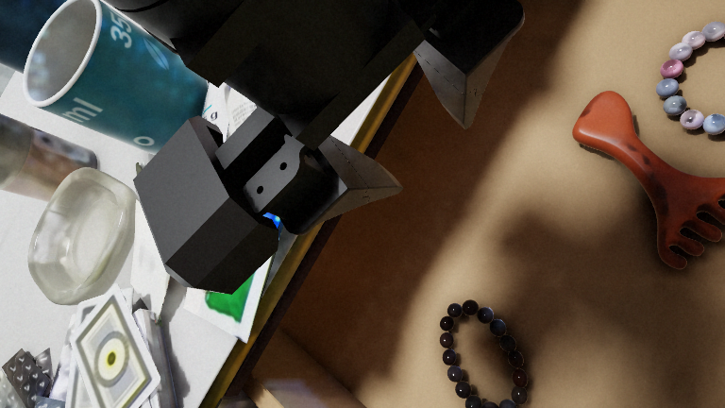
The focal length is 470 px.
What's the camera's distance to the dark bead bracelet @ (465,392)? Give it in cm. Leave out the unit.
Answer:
32.7
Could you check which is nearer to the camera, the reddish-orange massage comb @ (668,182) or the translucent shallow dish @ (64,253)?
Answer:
reddish-orange massage comb
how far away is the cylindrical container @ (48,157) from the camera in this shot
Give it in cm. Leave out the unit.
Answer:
37.8
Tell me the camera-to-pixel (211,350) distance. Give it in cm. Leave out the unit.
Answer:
29.4
